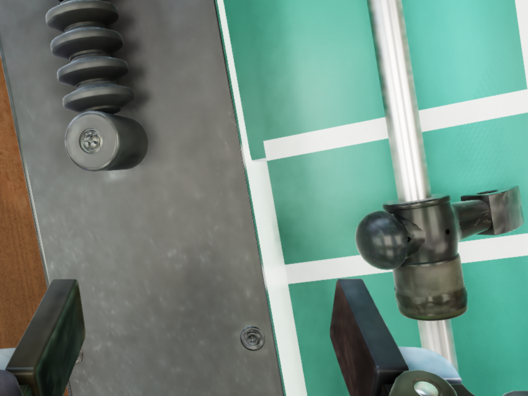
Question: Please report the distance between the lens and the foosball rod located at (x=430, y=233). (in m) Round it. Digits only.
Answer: 0.22

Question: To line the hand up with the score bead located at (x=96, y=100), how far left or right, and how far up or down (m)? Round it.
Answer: left by 0.05 / up by 0.04

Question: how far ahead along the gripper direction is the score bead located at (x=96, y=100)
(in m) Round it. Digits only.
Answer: 0.08

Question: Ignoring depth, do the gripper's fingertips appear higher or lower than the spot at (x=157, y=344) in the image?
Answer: higher

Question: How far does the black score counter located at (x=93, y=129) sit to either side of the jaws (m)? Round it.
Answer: left by 0.05

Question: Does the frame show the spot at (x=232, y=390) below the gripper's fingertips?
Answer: yes

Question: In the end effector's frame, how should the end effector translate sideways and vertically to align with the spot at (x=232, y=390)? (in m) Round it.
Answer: right by 0.01 / down by 0.09

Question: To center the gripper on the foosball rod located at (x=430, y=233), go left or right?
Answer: right

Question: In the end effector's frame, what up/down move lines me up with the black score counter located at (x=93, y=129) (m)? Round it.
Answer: up by 0.03

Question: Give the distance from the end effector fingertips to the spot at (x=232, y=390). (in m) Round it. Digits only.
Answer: 0.10

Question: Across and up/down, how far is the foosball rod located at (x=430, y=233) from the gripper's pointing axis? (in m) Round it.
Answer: right by 0.11 / down by 0.02

